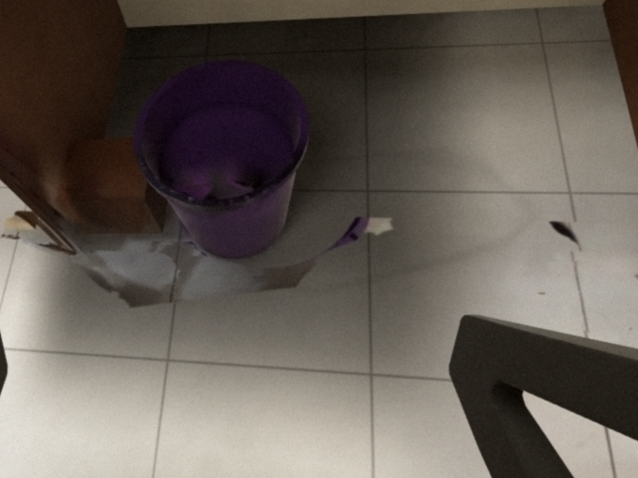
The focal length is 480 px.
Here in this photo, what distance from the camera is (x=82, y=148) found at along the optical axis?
959 millimetres

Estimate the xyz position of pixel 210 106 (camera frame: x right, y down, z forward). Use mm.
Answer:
(-233, -263, 948)

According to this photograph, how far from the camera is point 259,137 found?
0.940 m

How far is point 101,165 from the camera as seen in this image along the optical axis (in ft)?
3.100

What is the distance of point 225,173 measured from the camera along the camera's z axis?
0.896 meters

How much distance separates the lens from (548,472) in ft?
0.279

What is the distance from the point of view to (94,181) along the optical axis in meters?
0.928

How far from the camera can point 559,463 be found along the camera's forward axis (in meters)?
0.087

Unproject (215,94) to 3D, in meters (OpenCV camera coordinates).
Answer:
(-0.217, -0.280, 0.928)

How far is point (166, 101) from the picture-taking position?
864 millimetres
